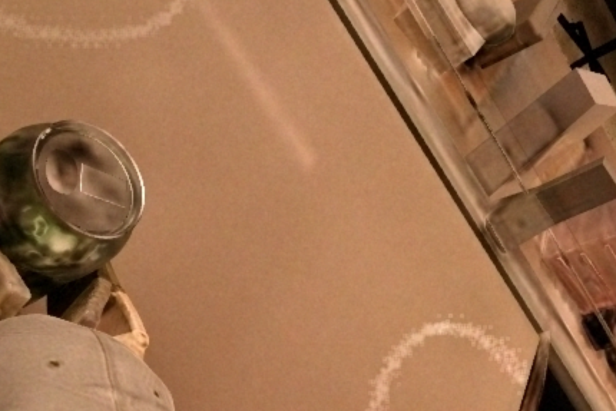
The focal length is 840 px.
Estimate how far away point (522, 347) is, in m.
0.920
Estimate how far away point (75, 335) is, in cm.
30.6
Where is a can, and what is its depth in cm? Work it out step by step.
Location: (73, 171)
Endpoints: (14, 130), (99, 267)
Apparent size = sqrt((99 - 14)**2 + (267 - 130)**2) = 161 px
Physical size ~ 6.6 cm
Depth = focal length * physical size / apparent size = 840 * 6.6 / 161 = 34.4 cm
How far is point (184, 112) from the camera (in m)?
0.610
